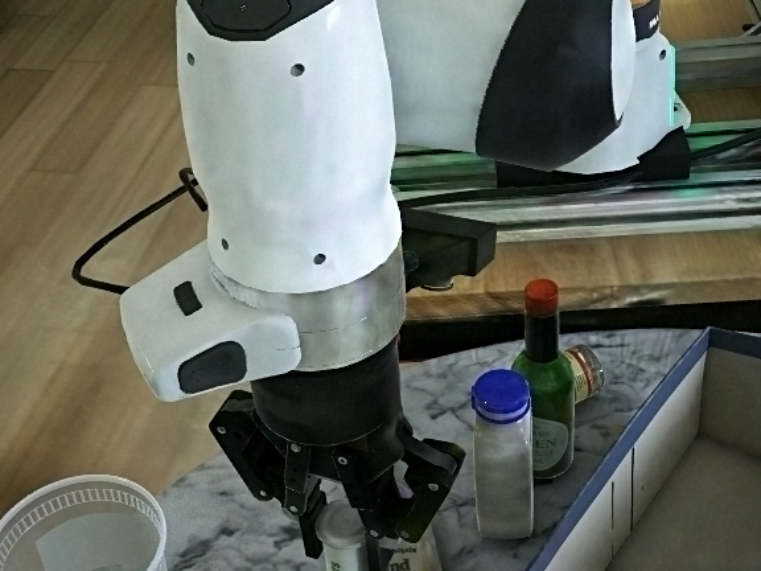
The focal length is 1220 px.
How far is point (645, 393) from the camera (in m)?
1.021
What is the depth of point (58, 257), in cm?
249.2
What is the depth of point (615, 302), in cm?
106.0
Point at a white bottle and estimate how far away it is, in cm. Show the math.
Position in the image: (492, 471)
Edge pixels: (474, 469), (532, 468)
Apparent size = √((532 - 474)² + (469 - 468)²) = 58 px
Physical size ≈ 4.1 cm
Distance = focal length × physical size / apparent size = 1220 × 4.1 / 58 = 86.2 cm
